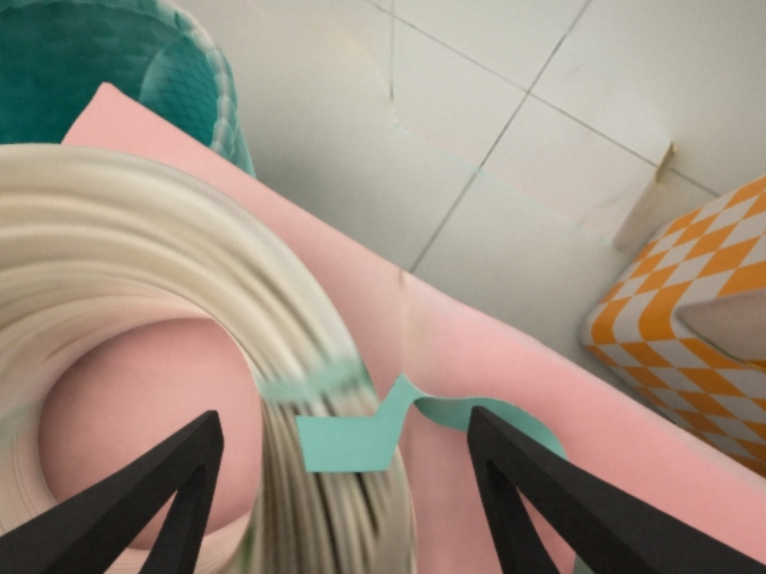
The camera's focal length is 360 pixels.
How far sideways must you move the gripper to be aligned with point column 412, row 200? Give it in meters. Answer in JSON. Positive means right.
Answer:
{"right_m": 0.092}
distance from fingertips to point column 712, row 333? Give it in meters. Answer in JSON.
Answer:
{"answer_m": 0.335}
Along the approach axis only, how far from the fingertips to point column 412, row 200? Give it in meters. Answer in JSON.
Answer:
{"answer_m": 0.415}
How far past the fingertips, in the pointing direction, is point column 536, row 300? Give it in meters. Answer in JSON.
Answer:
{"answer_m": 0.335}
